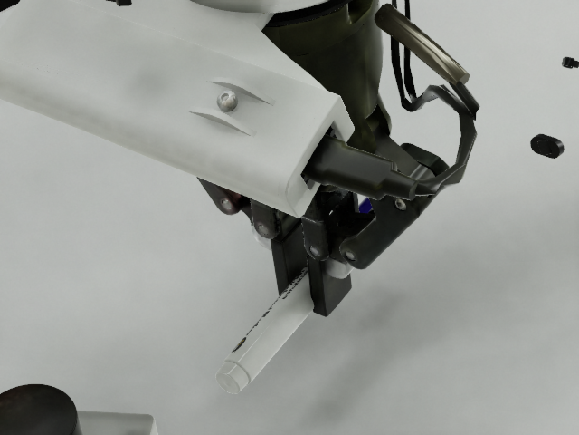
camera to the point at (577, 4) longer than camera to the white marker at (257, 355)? yes
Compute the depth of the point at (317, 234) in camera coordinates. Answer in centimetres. 61.8 centimetres
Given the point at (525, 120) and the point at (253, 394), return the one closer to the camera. the point at (253, 394)
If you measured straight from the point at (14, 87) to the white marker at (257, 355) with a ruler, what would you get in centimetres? 17.5 centimetres
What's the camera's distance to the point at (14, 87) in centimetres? 51.5 centimetres
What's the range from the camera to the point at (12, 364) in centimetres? 70.2 centimetres
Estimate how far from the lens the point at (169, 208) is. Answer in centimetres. 77.1 centimetres
